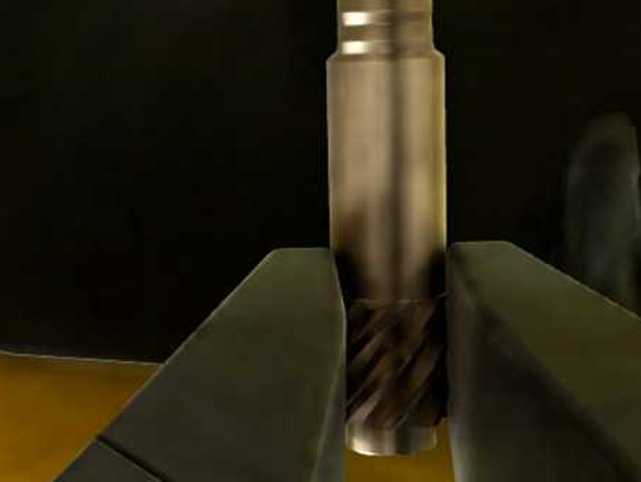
what's the real distance the point at 625,92 to the metal cylindrical shaft at 379,30
Round it.
6 cm.
Looking at this photo, what's the depth of the metal cylindrical shaft at 379,30? Round it.
10 cm.
distance camera the point at 625,92
Round it.
16 cm.
Give me the range from the camera to the point at 175,347. Round it.
17 cm.
camera to the point at 628,78 distance pls
Round it.
16 cm.
distance from the point at 363,289 to the point at 43,268? Round it.
7 cm.
Can you tell how far the point at 43,268 is from the camera? Round it.
17 cm.
